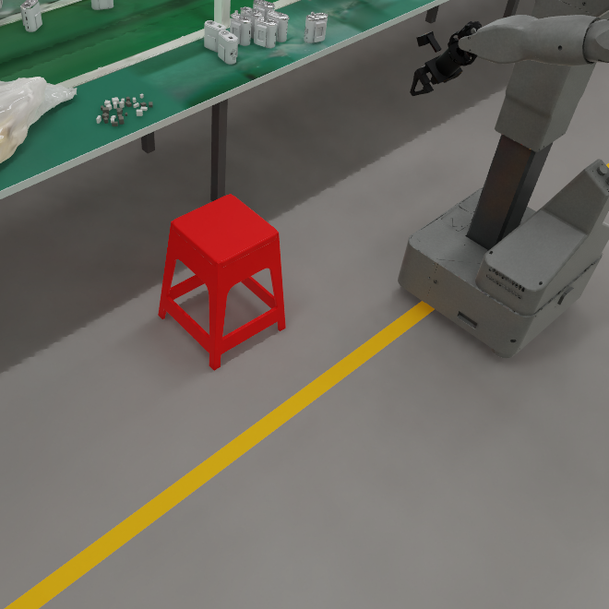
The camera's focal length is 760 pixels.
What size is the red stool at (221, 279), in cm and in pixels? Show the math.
True size ~ 46.0 cm
Edge pixels: (183, 215), (254, 334)
Apparent size = sqrt((254 - 183)**2 + (334 - 215)**2) = 139 px
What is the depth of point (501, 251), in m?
2.350
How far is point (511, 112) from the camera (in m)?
2.208
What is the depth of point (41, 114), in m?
2.064
